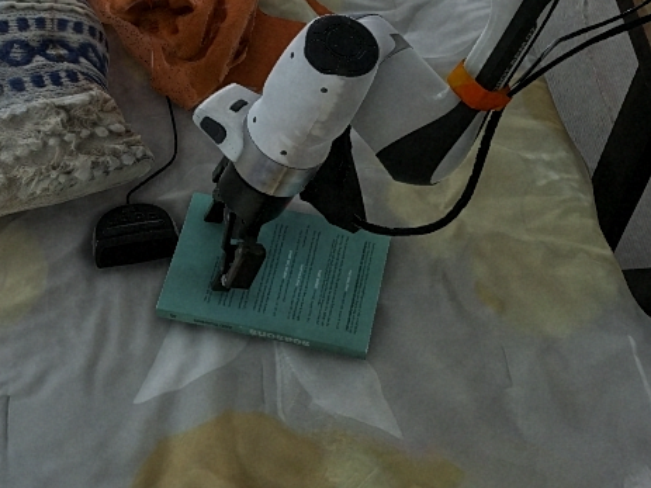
The straight-line distance between the spot at <196, 256> and the black alarm clock at <137, 224> is 0.08 m.
The spot at <603, 9> is more remote from the camera than the black alarm clock at <137, 224> by 1.22 m.
The camera depth at the spot at <196, 256> is 1.26 m.
Looking through the camera, the spot at <172, 297> is about 1.23 m away.
The distance from the camera to the spot at <229, 429> is 1.16 m.
The camera depth at the spot at <273, 208> is 1.13 m.
The image puts the spot at <475, 329> at a depth of 1.24 m.
